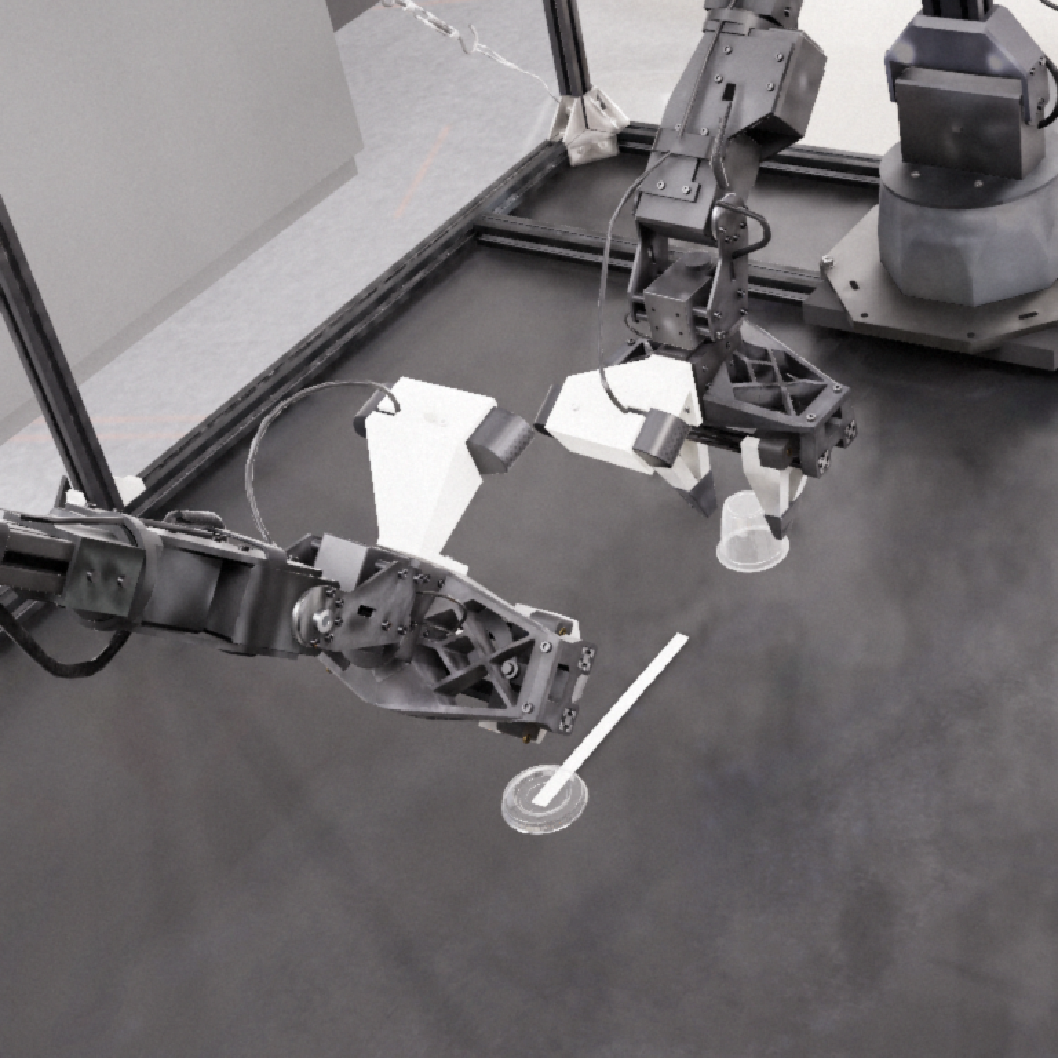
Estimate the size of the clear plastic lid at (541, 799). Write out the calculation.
Physical size: about 4.6 cm
Endpoints: (503, 799), (588, 799)
Size in pixels = 588 - 503 = 85 px
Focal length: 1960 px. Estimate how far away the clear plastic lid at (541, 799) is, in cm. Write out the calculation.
Distance = focal length * physical size / size in pixels = 1960 * 4.6 / 85 = 106.1 cm
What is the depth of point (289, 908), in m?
1.028
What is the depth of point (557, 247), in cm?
151.5
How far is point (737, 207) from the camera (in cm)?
102.2
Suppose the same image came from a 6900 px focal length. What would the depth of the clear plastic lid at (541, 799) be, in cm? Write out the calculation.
Distance = focal length * physical size / size in pixels = 6900 * 4.6 / 85 = 373.4 cm
